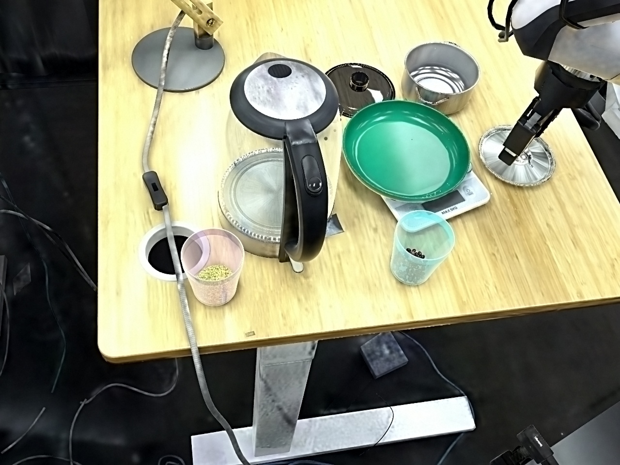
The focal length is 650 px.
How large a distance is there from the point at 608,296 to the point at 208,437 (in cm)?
95.9

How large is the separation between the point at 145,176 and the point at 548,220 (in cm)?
57.9

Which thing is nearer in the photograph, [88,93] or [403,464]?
[403,464]

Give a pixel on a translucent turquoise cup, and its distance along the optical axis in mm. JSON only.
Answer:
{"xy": [422, 224], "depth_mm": 856}

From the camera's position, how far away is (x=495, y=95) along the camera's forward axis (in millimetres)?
1084

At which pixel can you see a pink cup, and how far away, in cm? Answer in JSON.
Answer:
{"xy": [200, 245], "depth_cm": 81.1}

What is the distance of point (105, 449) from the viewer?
1.488 m

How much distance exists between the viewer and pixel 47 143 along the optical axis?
1.950m

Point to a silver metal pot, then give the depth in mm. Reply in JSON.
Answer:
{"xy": [441, 87], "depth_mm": 1078}

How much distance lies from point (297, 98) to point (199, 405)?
1049 millimetres

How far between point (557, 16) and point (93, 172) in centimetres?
157.4

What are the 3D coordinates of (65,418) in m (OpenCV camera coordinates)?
(-0.568, 0.431, 1.518)

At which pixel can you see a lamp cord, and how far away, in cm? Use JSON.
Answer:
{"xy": [149, 176], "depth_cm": 90.9}

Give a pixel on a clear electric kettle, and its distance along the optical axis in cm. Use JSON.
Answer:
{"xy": [271, 115], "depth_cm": 69.8}

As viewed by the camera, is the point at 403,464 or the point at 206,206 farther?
the point at 403,464

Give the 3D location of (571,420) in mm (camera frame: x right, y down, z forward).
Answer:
(650, 467, 1626)

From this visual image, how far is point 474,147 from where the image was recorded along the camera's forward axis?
1.016m

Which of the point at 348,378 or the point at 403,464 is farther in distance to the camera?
the point at 348,378

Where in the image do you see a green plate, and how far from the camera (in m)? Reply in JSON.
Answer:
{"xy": [386, 157], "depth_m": 0.952}

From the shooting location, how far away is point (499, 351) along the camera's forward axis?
1.711 m

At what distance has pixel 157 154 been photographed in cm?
95.2

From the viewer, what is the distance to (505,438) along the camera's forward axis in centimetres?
158.6

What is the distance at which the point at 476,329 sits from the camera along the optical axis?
1.741m
